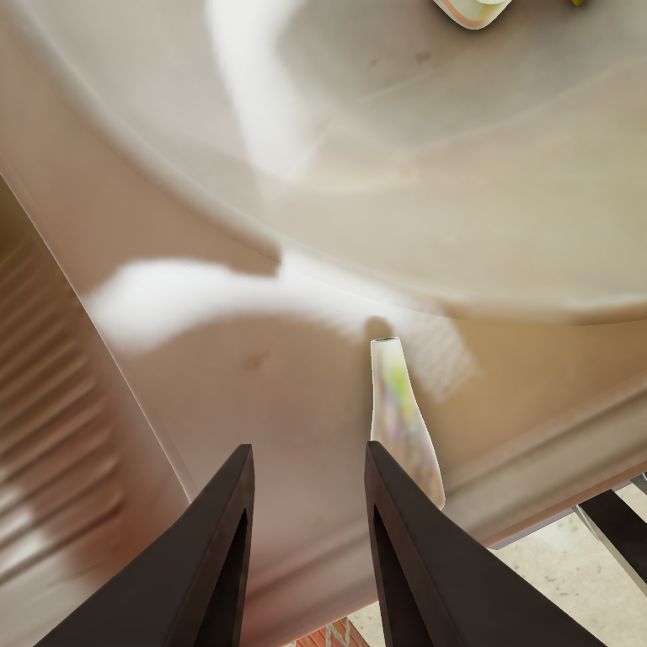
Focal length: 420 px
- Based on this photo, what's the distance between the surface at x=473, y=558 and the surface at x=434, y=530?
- Approximately 0.8 centimetres
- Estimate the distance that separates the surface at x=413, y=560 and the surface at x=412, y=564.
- Approximately 0.1 centimetres
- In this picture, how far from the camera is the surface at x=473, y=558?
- Approximately 6.0 centimetres
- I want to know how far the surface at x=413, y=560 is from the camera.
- Approximately 6.5 centimetres
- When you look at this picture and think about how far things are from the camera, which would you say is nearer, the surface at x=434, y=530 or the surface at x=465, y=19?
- The surface at x=434, y=530
